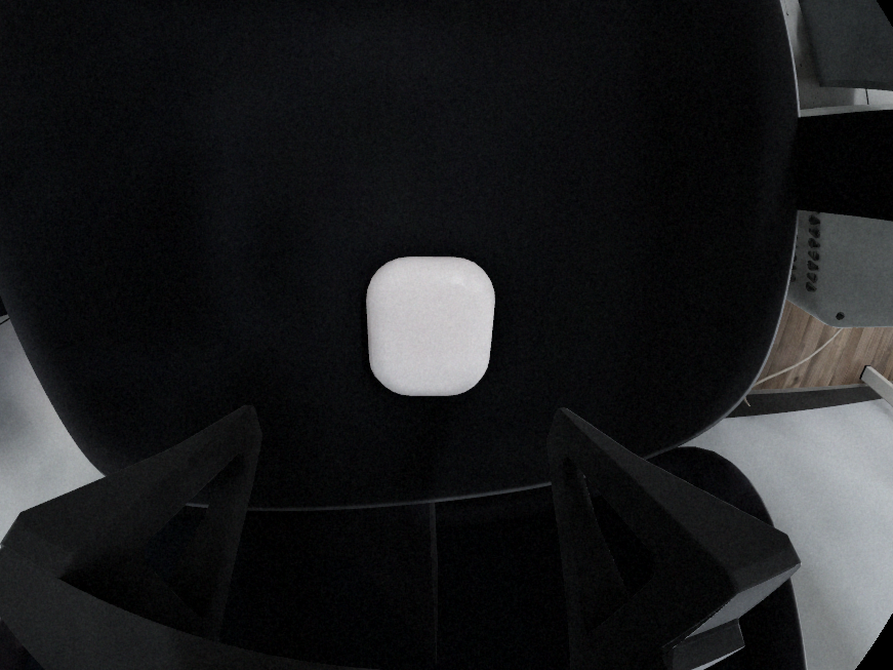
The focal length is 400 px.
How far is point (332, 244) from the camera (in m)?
0.164
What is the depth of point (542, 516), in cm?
26.2
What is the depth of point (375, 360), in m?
0.165
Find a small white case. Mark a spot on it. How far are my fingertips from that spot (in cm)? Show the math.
Where the fingertips would meet: pixel (403, 426), depth ≈ 11.4 cm
Small white case: pixel (423, 351), depth ≈ 16.0 cm
Forward = object depth − fingertip depth = 16.0 − 11.4 = 4.6 cm
Right of the fingertips ≈ 1.0 cm
Down from the fingertips ≈ -1.8 cm
Distance = √(forward² + right² + down²) = √(4.6² + 1.0² + (-1.8)²) = 5.0 cm
